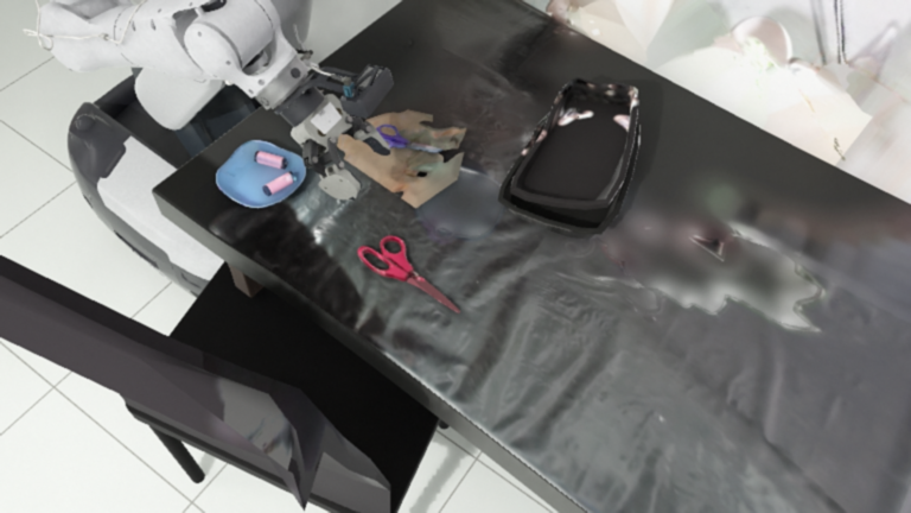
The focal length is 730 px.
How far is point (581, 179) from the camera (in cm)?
111.6
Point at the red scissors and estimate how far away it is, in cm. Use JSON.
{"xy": [401, 261], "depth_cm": 108.0}
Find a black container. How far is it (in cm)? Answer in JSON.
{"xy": [587, 188], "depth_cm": 110.1}
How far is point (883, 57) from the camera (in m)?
1.092
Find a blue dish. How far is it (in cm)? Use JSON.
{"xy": [236, 175], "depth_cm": 115.4}
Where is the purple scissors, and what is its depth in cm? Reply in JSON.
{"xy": [396, 138], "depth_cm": 121.0}
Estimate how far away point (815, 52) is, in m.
1.151
